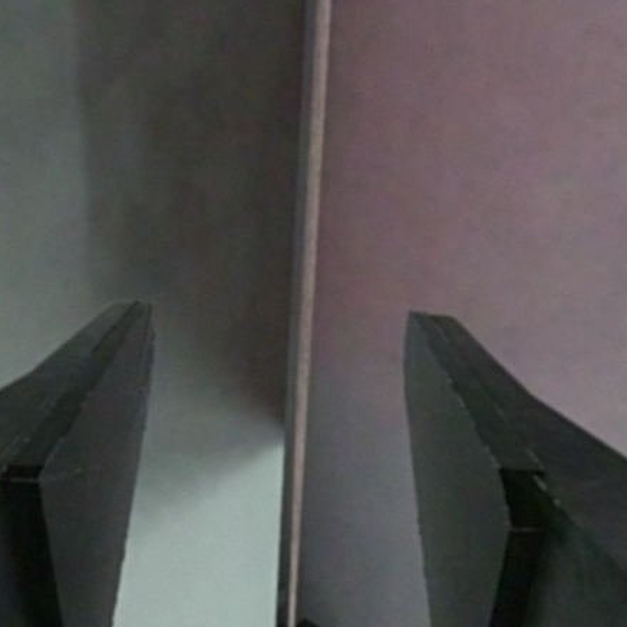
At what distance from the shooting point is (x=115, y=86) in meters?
0.231

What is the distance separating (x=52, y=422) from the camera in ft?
0.312

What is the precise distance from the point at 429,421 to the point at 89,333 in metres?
0.047

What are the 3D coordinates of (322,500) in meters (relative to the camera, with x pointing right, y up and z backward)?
(0.003, -0.085, -0.440)

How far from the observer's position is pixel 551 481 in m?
0.086

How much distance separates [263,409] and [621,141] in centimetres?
15.0

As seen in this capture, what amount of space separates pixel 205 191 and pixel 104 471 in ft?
0.549

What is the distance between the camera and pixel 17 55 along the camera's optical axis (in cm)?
20.3

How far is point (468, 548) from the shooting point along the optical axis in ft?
0.337

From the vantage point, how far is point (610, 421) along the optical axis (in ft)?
1.105

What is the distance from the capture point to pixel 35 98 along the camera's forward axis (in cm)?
21.1

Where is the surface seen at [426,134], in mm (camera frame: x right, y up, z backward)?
(40, 65, -338)

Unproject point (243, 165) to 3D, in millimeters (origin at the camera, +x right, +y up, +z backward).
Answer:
(-22, 45, -284)

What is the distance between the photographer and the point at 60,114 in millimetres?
219

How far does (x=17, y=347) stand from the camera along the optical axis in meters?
0.232
